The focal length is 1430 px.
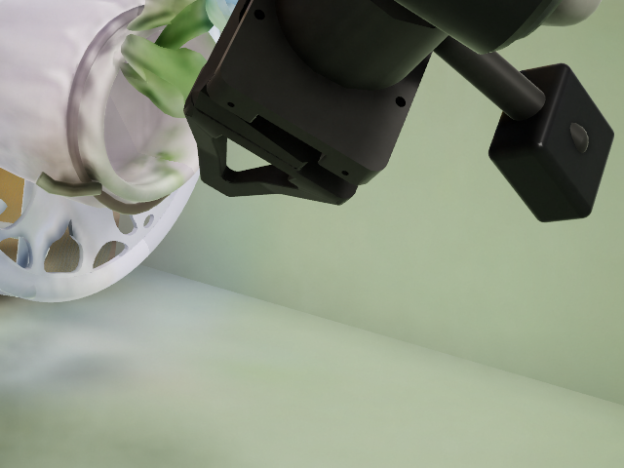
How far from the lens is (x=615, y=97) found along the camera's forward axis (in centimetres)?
94.7

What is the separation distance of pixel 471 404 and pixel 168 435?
228 millimetres

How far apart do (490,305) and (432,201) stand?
0.086m

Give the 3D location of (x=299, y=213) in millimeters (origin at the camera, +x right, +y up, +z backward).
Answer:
(-9, 16, -1086)

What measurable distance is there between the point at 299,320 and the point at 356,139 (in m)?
0.596

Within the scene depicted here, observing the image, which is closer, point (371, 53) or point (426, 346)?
point (371, 53)

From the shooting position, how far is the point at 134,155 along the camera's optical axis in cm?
70.7

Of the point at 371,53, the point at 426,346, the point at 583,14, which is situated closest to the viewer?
the point at 583,14

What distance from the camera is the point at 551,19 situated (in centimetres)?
40.1

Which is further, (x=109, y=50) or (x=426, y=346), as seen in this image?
(x=426, y=346)

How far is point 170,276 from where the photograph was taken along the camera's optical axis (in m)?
1.146

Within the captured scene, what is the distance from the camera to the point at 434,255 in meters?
1.028

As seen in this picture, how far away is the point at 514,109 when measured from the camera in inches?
19.46

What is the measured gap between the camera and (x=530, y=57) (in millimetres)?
976

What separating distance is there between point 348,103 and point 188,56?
0.612ft

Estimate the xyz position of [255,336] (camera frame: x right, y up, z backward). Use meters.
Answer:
(-0.039, -0.072, -1.000)

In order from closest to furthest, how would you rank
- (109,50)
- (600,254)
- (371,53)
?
1. (371,53)
2. (109,50)
3. (600,254)

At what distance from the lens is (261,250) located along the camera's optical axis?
43.58 inches

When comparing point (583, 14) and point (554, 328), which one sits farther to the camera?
point (554, 328)

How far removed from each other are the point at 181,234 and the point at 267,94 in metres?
0.686

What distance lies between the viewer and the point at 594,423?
0.910m

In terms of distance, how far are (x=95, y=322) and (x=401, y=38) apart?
1.859 ft

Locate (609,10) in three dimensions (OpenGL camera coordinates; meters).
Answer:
(0.197, 0.148, -0.944)
